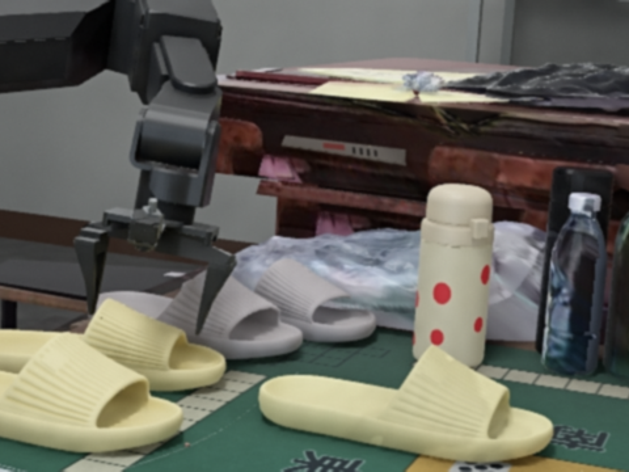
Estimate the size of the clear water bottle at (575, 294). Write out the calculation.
Physical size ≈ 16.9 cm
Edge pixels: (568, 374), (583, 211)
Size in the image = sqrt((583 - 568)^2 + (374 - 211)^2) = 164 px
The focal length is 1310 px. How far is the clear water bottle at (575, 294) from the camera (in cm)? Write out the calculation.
Distance = focal length * physical size / size in the image = 1310 * 16.9 / 164 = 135.0 cm
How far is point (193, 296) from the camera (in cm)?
136.0
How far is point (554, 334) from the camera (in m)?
1.353
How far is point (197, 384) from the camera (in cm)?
121.5
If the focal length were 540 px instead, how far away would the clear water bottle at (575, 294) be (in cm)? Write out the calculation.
Distance = focal length * physical size / size in the image = 540 * 16.9 / 164 = 55.6 cm
